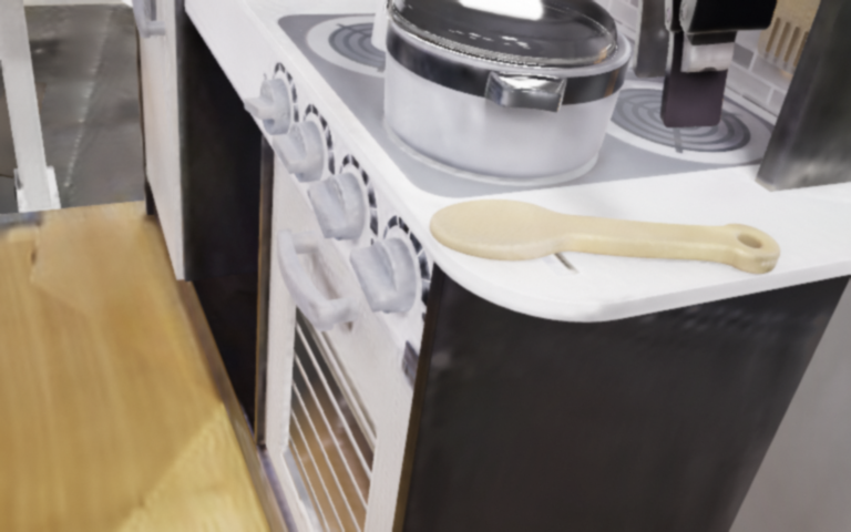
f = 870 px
Distance between the hob knob at (346, 206) and the wooden spoon at (535, 235) please
Answer in a sentence.

The straight-line distance between the hob knob at (346, 206) and the wooden spoon at (535, 235) is 0.148 metres.

Guess how far the hob knob at (346, 206) is from the lens. Answer in a sentence.

From the viewpoint of this photo, the hob knob at (346, 206) is 0.488 metres away.

the hob knob at (346, 206), width
Answer in a sentence.

The physical width of the hob knob at (346, 206) comes out to 0.029 metres.

What's the distance to the wooden spoon from the camera position? Answer in a sentence.

The estimated depth of the wooden spoon from the camera is 0.374 metres.

